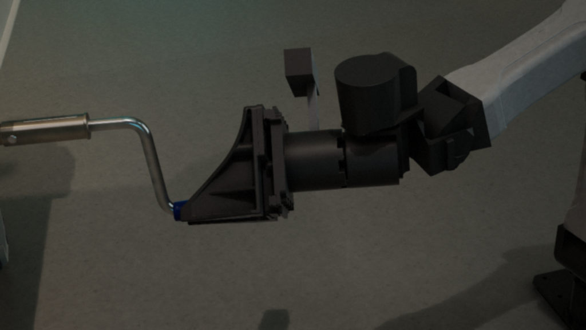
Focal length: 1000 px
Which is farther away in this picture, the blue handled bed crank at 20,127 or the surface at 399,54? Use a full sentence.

In this photo, of the blue handled bed crank at 20,127 and the surface at 399,54, the more distant one is the surface at 399,54.

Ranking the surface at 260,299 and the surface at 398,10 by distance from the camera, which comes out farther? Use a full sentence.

Out of the surface at 260,299 and the surface at 398,10, the one further from the camera is the surface at 398,10.

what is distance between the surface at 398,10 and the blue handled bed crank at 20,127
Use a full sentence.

From the surface at 398,10 to the blue handled bed crank at 20,127 it is 4.6 feet.

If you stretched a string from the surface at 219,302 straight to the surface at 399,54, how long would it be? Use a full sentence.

The surface at 219,302 and the surface at 399,54 sit about 2.7 feet from each other.

